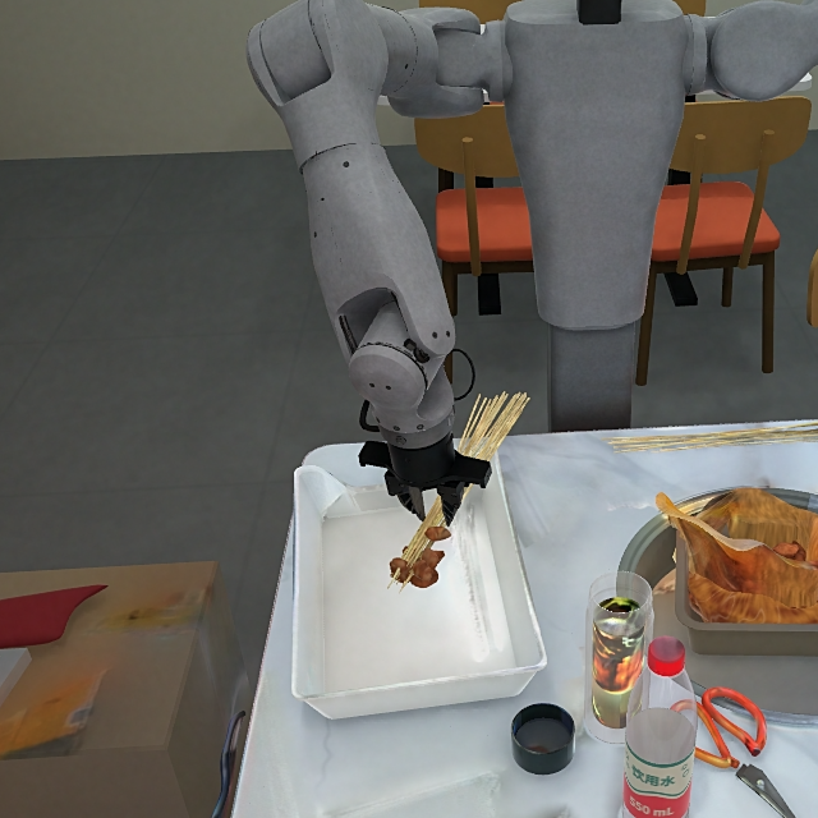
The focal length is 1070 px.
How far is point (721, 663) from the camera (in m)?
1.27
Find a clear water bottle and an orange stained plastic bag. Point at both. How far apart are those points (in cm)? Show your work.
Clear water bottle: at (661, 734), depth ~ 89.9 cm
Orange stained plastic bag: at (720, 587), depth ~ 129.9 cm
Gap across the image ~ 12.8 cm
Depth gap = 129.9 - 89.9 = 40.0 cm
Total distance = sqrt(gap across the image**2 + depth gap**2) = sqrt(12.8**2 + 40.0**2) = 42.0 cm
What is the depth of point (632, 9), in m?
1.26
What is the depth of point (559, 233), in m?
1.39
